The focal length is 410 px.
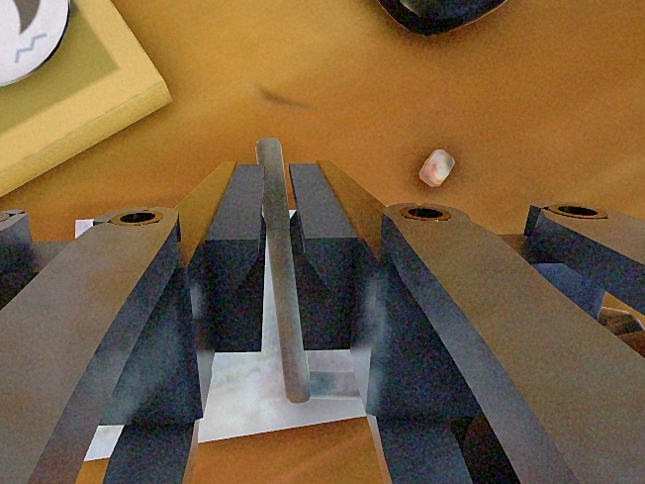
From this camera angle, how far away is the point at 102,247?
37 millimetres

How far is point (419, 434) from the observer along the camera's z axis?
0.054 metres

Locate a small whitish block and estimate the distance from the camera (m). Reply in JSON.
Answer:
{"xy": [431, 167], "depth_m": 0.174}

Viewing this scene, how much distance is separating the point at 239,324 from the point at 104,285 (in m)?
0.034

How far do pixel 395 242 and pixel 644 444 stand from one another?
0.096ft

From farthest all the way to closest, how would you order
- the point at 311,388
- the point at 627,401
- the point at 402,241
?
the point at 311,388 → the point at 402,241 → the point at 627,401

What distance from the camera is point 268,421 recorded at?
0.147 m

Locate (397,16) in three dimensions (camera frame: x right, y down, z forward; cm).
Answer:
(2.9, -9.0, 17.3)

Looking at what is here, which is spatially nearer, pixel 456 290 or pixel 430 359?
pixel 456 290

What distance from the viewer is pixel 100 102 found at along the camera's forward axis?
0.137m

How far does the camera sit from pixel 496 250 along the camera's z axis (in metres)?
0.040

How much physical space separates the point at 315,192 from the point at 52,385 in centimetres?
6.8

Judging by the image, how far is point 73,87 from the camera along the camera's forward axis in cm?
13.6

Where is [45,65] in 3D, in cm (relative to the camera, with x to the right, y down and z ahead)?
(-9.6, -6.0, 13.5)

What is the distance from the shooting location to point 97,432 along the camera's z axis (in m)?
0.132

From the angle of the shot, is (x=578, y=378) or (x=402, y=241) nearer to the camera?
(x=578, y=378)

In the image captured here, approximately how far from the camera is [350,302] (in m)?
0.064

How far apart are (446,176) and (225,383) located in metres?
0.119
